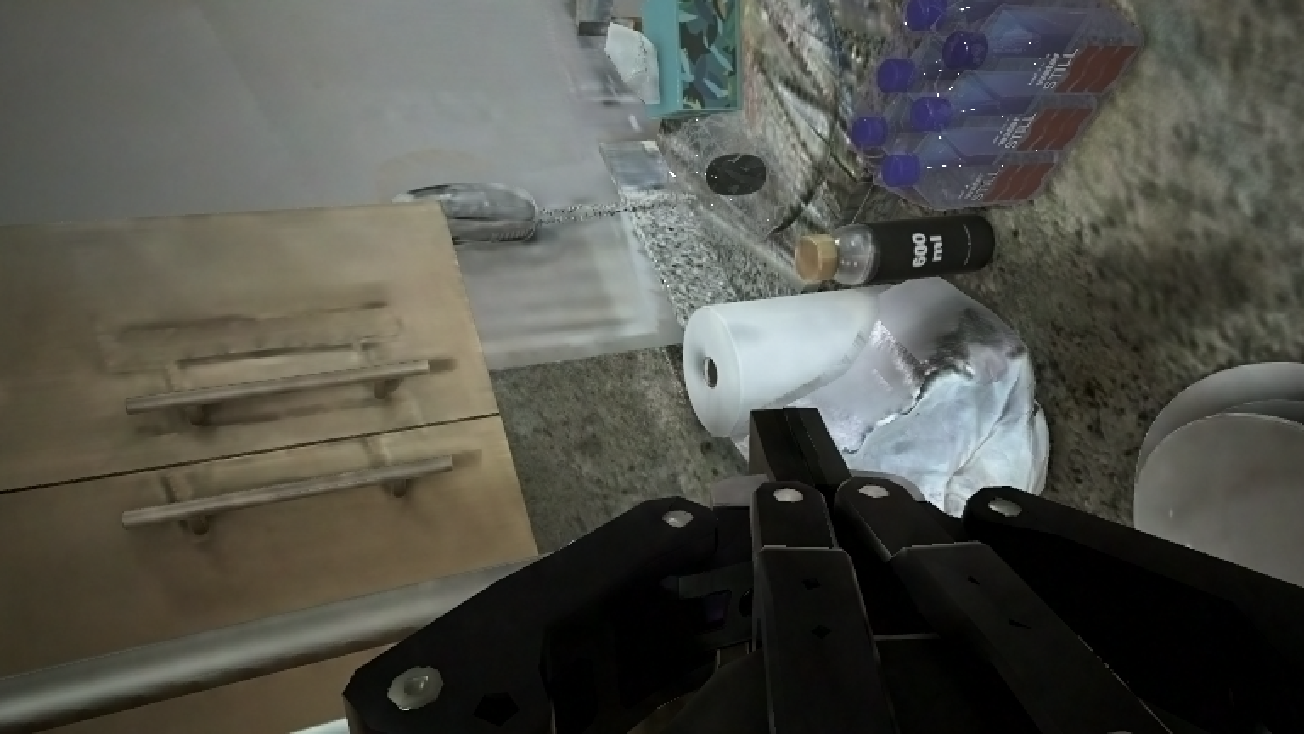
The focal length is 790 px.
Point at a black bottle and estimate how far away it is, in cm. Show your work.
Position in the image: (836, 255)
Edge pixels: (891, 219), (898, 280)
Span in pixels = √((898 - 891)² + (280 - 219)²) = 61 px
Physical span ≈ 6.6 cm
Distance = focal length × physical span / span in pixels = 790 × 6.6 / 61 = 85.5 cm
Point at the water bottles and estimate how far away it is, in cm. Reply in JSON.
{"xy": [983, 62], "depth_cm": 65.4}
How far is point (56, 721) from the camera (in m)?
0.148
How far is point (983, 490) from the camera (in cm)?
12.5
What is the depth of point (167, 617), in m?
0.487
